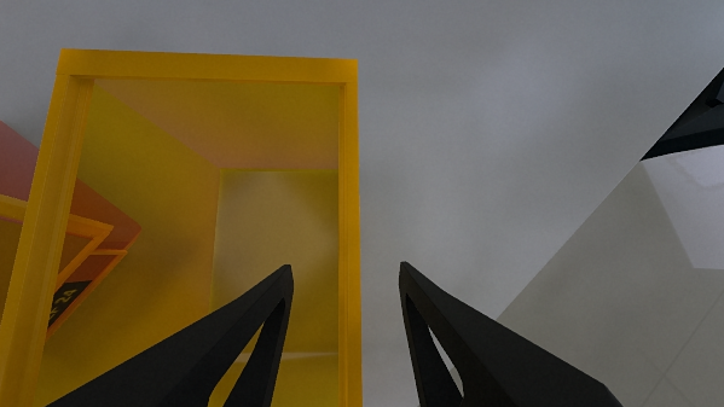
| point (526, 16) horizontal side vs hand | right |
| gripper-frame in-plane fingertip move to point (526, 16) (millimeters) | right: 232, then up: 160 |
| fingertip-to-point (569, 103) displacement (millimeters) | right: 268, then up: 63, then forward: 209 |
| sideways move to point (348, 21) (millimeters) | right: 5 |
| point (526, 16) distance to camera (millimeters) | 298 |
